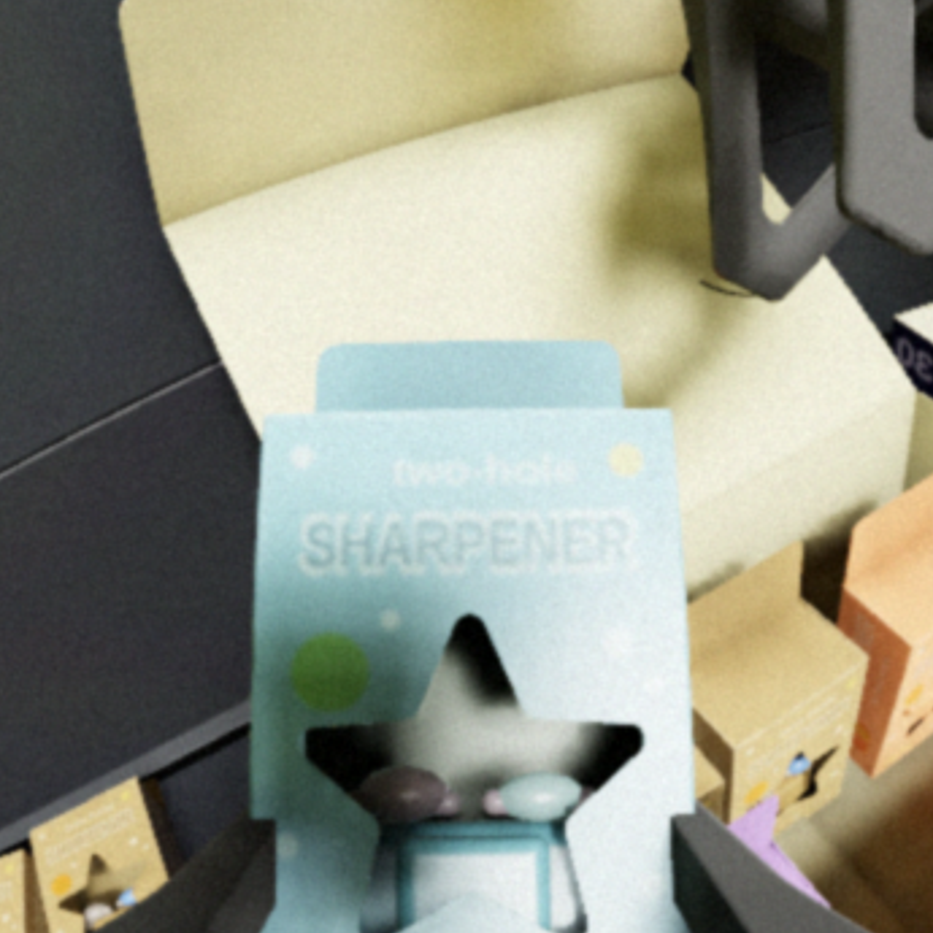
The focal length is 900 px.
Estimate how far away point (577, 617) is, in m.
0.10
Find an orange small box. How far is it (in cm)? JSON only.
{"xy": [918, 631], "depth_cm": 24.2}
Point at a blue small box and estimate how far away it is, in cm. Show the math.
Pixel: (412, 582)
Edge pixels: (251, 695), (688, 695)
Span in pixels = 688 - 251 = 437 px
Real span ≈ 5.0 cm
Distance from the camera = focal length × real span / span in pixels = 900 × 5.0 / 437 = 10.3 cm
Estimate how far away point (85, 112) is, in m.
0.23
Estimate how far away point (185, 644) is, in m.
0.35
